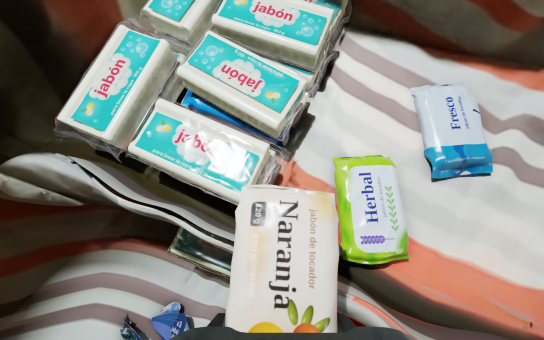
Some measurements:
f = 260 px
**camera to the green soap bar at (x=368, y=236) distance pls
Tell me briefly.**
Maybe 9.0 in.

**the wrapped soap bar at (x=453, y=117) further than 14 in from cam
Return a boolean.**
False

**Measure the straight-line distance from the green soap bar at (x=368, y=236) to the spot at (x=285, y=217). Tell me briefly.**
I'd say 5.1 in.

**what depth is the spot at (x=126, y=190) at
Tell me briefly.**
Approximately 8.8 in.

**the depth at the spot at (x=301, y=231)? Tell me briefly.**
5.2 in from the camera.

**what's the gap in depth from the spot at (x=293, y=211) to the spot at (x=353, y=289)
Tell me briefly.**
I'd say 2.5 in.

**depth of the spot at (x=370, y=196)
Tell me briefly.**
Approximately 9.4 in.

**From the camera, how far is the spot at (x=285, y=217)? Tell me briefly.**
I'd estimate 5.3 in.

